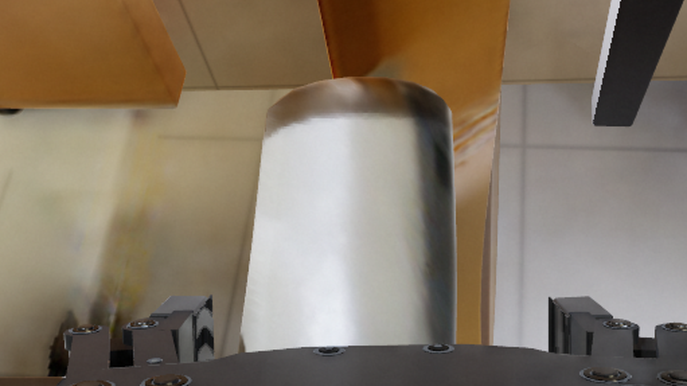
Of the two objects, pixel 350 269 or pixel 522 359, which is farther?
pixel 350 269

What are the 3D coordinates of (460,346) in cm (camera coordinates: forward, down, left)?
(13.4, 2.3, -1.8)

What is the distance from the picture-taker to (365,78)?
0.703 ft

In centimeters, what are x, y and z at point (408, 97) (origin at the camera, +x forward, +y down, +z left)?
(21.1, -2.3, -1.6)

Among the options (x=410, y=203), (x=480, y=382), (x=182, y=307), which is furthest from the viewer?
(x=410, y=203)

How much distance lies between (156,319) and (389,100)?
78 millimetres

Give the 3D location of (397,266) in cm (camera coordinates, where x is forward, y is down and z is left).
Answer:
(18.7, 1.6, -1.1)

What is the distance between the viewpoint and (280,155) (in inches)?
8.21

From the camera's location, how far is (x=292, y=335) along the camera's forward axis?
0.182 meters

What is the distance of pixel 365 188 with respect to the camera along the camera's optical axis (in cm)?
19.6

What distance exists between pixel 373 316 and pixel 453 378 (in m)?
0.063

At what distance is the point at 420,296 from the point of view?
0.607ft

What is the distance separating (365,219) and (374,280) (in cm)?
1.5

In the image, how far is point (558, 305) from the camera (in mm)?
178

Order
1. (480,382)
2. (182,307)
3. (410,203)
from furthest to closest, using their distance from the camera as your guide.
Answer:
(410,203), (182,307), (480,382)

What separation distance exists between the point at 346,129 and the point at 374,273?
0.038m

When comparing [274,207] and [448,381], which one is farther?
[274,207]

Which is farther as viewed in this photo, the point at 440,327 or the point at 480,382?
the point at 440,327

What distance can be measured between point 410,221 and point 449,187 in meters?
0.017

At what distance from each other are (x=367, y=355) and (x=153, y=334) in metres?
0.045

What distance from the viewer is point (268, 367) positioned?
0.413 feet

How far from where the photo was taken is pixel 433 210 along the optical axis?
197 millimetres

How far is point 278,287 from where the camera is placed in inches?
7.47
